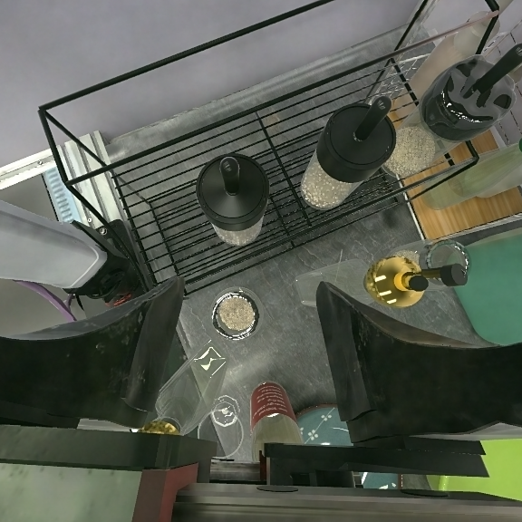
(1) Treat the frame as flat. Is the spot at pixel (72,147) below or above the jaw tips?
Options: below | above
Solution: above
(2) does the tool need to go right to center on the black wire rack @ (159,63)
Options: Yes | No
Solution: No
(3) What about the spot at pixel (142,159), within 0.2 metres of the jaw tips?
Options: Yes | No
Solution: No
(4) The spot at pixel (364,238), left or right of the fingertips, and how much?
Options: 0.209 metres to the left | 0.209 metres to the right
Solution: 0.209 metres to the right
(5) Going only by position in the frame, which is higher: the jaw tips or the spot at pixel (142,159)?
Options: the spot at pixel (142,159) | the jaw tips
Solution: the spot at pixel (142,159)
